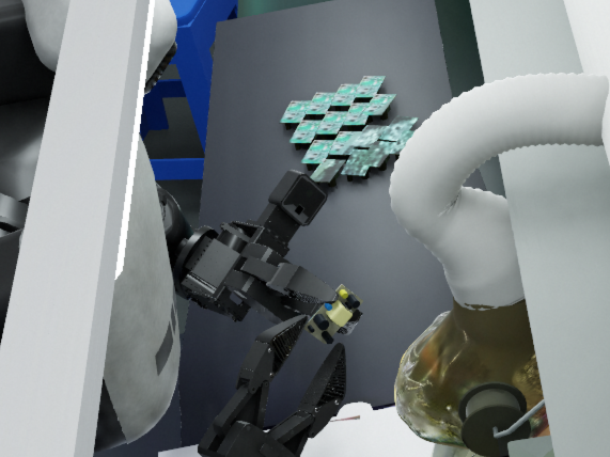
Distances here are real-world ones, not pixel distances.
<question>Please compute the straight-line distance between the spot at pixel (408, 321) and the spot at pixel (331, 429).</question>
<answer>roughly 0.20 m</answer>
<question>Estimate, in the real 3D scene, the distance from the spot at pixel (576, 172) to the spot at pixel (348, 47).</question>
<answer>It comes to 1.27 m.</answer>
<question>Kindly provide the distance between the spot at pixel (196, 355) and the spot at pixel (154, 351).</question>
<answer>About 0.60 m, straight-line.</answer>
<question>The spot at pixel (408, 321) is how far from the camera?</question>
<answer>Roughly 2.19 m.</answer>
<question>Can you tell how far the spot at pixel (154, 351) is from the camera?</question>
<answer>That's 1.61 m.</answer>
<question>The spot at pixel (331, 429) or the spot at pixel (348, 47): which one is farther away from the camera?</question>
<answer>It would be the spot at pixel (348, 47).</answer>
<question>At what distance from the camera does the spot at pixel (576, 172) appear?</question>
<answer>About 1.54 m from the camera.</answer>
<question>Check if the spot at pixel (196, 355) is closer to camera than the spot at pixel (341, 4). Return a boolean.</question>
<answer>true</answer>
